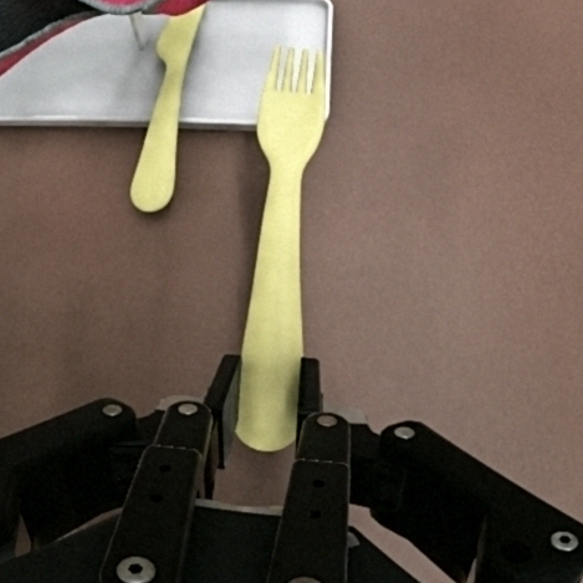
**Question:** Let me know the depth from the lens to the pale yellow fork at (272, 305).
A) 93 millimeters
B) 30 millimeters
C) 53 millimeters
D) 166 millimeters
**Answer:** D

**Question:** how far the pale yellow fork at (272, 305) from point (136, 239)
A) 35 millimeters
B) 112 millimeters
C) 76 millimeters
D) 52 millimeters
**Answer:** B

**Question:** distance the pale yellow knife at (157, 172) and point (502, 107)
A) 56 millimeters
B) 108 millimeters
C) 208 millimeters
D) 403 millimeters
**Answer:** C

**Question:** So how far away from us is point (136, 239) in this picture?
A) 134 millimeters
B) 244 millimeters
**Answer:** B

